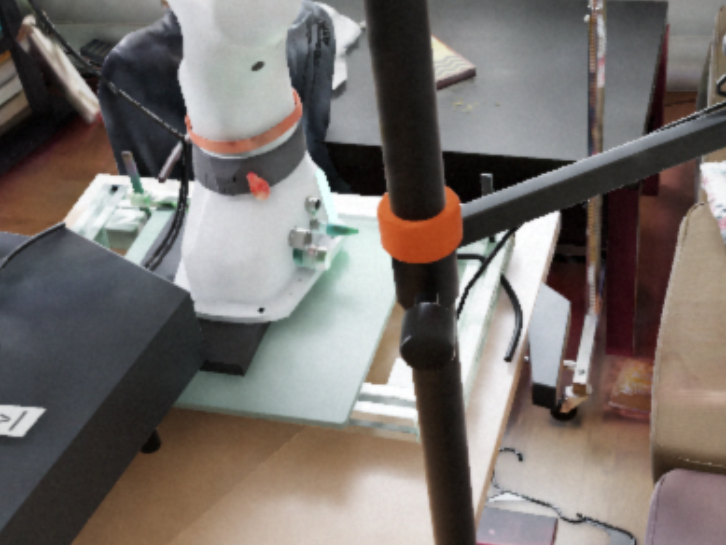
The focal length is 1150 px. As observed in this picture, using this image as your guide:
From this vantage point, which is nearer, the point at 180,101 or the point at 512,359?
the point at 512,359

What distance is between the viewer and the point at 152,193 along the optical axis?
1402 millimetres

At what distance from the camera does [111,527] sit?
1.100 m

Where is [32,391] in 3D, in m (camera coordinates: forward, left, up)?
(1.030, 0.293, -0.105)

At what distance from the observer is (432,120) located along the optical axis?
60.8 centimetres

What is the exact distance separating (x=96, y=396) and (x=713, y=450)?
78.0 centimetres

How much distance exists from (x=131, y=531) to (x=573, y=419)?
114.3cm

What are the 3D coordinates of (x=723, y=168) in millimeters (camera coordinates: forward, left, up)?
(1780, -566, 163)

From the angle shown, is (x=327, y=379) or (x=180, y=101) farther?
(x=180, y=101)

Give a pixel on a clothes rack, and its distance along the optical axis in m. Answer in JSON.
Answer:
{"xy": [586, 349], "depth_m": 2.019}

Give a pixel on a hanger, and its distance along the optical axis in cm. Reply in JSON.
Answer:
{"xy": [628, 540], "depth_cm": 185.0}

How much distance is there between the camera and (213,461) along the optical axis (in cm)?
114.5

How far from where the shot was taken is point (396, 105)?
59.6 centimetres

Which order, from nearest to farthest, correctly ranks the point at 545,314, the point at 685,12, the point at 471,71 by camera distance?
the point at 545,314 < the point at 471,71 < the point at 685,12

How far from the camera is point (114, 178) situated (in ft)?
5.031

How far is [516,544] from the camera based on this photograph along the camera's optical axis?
5.695 ft

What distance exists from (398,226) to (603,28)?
1162 millimetres

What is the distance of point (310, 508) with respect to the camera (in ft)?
3.566

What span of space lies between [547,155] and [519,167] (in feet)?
0.171
